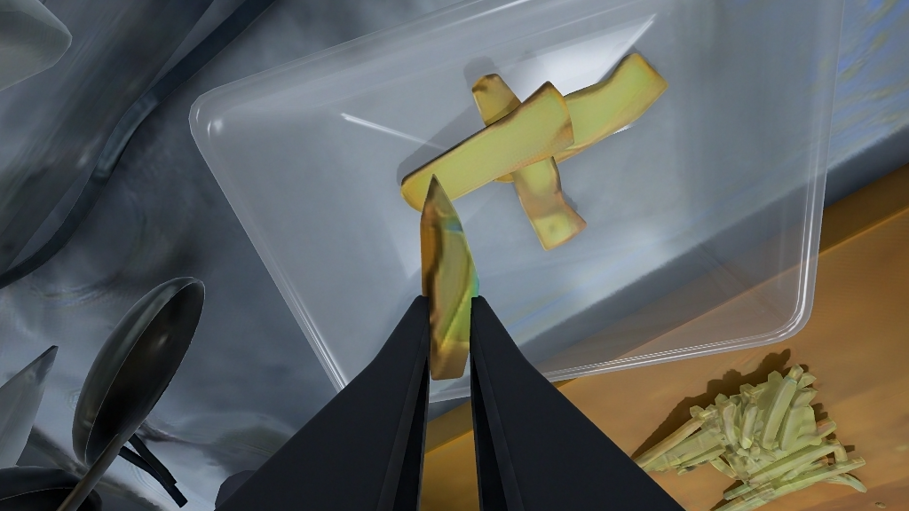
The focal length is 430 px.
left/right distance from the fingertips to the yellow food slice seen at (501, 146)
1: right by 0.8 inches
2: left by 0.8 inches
1
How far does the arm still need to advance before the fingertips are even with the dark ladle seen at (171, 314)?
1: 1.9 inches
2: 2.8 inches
1
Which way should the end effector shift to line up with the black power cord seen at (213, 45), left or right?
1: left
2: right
1
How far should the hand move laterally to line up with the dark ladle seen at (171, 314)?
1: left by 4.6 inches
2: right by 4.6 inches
1
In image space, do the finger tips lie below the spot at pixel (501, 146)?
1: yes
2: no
1
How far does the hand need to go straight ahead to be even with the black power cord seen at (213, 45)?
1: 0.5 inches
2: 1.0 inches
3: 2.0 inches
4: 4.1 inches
4
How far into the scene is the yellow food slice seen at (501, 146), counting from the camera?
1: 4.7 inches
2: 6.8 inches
2
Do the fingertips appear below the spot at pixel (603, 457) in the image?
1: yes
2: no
2
